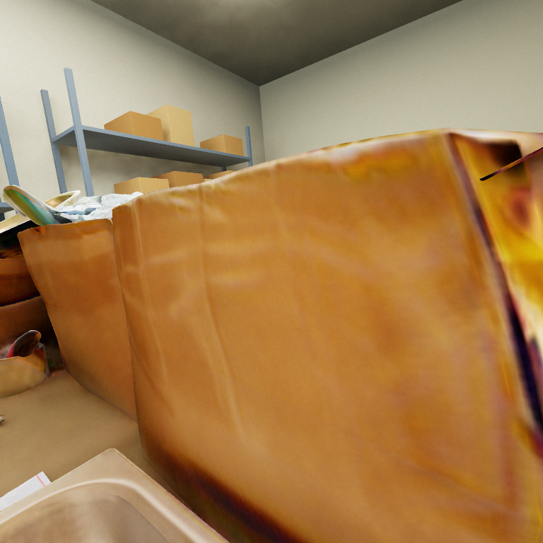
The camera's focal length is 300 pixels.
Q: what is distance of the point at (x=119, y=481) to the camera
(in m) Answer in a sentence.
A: I'd estimate 0.198 metres.
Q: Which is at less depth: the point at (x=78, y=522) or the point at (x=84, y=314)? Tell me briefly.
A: Closer: the point at (x=78, y=522)
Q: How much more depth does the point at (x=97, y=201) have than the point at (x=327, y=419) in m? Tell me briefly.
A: Around 0.301 metres, I think.
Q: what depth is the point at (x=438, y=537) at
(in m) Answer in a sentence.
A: I'd estimate 0.114 metres.
